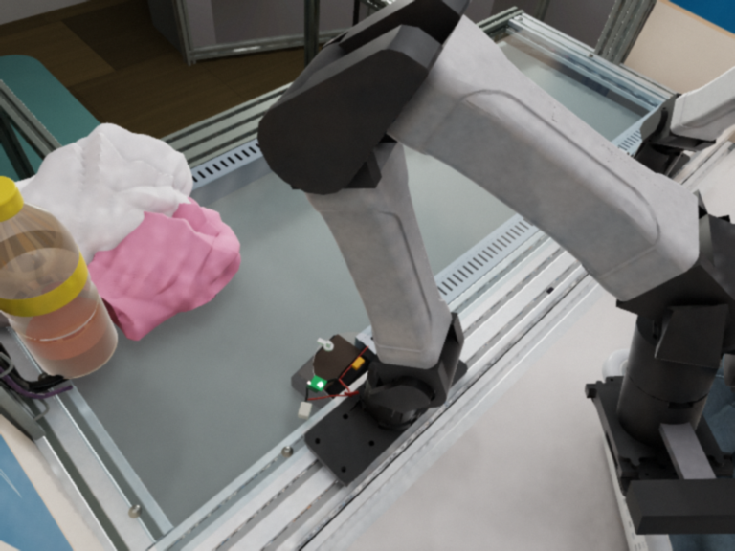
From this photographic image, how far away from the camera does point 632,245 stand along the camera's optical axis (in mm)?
309

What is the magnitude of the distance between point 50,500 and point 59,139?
45.02 inches

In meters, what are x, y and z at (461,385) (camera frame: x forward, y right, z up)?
(0.648, 0.111, -0.130)

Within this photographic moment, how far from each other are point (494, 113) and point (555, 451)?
17.72 inches

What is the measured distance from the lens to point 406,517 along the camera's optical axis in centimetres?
55.1

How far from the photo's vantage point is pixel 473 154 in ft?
1.007

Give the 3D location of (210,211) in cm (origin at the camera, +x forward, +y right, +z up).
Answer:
(73.6, -21.1, 8.5)

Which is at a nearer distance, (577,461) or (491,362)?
(577,461)

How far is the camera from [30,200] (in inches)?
24.05

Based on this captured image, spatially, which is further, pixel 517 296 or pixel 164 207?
pixel 517 296

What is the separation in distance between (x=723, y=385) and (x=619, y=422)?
0.176m

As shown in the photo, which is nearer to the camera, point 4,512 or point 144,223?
point 4,512

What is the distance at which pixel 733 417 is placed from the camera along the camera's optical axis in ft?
1.760

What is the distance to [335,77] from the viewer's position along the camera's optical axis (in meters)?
0.279

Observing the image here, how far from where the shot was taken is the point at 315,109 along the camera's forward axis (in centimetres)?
29.8

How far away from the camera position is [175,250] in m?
0.653

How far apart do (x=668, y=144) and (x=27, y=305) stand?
848mm
